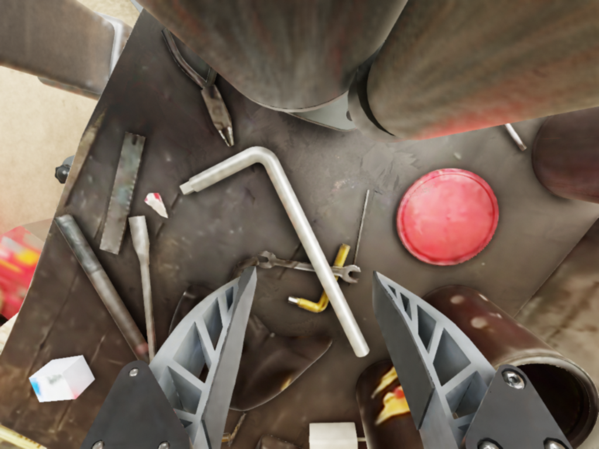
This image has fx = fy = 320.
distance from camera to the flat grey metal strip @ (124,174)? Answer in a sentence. The camera sees the flat grey metal strip @ (124,174) at a depth of 362 millimetres.
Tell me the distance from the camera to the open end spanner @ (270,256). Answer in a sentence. From where the picture was taken, the open end spanner @ (270,256) is about 375 millimetres away.
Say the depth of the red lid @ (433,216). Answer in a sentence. The red lid @ (433,216) sits 354 millimetres from the camera.
